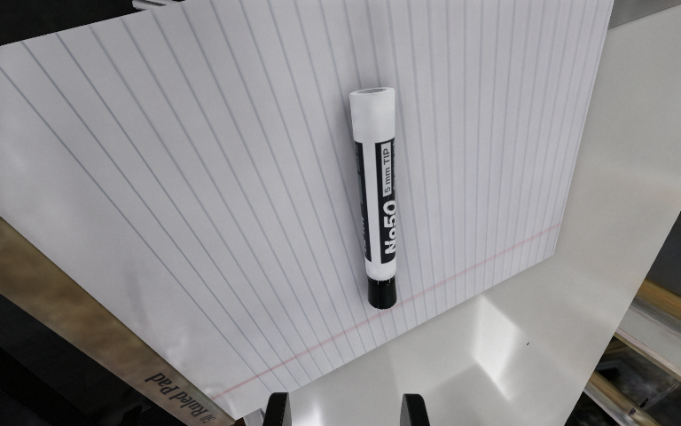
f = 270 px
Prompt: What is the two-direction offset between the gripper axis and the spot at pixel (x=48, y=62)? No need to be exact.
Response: 3 in to the left, then 5 in up.

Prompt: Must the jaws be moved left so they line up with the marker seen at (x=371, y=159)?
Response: No.

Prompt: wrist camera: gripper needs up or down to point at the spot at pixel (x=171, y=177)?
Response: Up.

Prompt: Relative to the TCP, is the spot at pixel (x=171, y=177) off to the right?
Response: No.

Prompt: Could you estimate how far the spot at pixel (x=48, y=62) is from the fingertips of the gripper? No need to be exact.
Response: 6 in.

